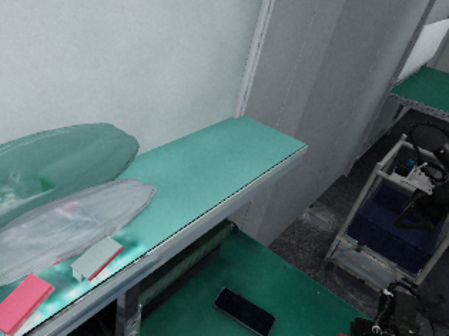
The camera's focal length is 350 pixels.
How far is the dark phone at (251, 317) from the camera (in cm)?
86.4
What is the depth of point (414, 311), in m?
0.62
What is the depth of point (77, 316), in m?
0.47
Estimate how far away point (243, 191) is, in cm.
71.7
